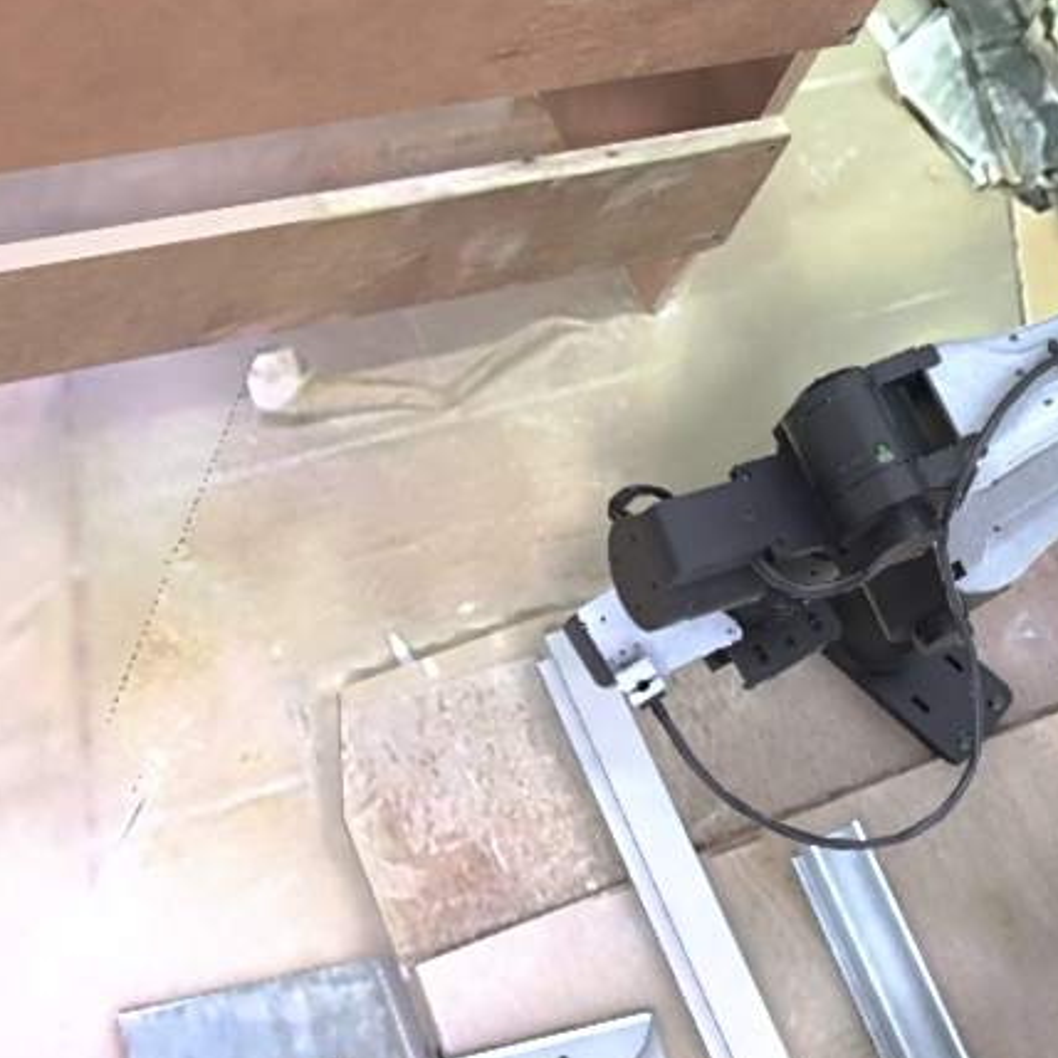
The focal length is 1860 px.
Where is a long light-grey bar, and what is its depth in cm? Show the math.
Location: (737, 1032)
Endpoints: (682, 1000), (748, 970)
Span in pixels = √((748 - 682)² + (1000 - 970)²) = 72 px
Actual span ≈ 4.3 cm
Distance from the camera = focal length × actual span / span in pixels = 1860 × 4.3 / 72 = 111.1 cm
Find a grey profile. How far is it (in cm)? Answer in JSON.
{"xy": [903, 1009], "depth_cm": 109.1}
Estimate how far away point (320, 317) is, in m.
1.121
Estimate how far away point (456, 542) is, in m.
1.212
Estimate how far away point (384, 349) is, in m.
1.264
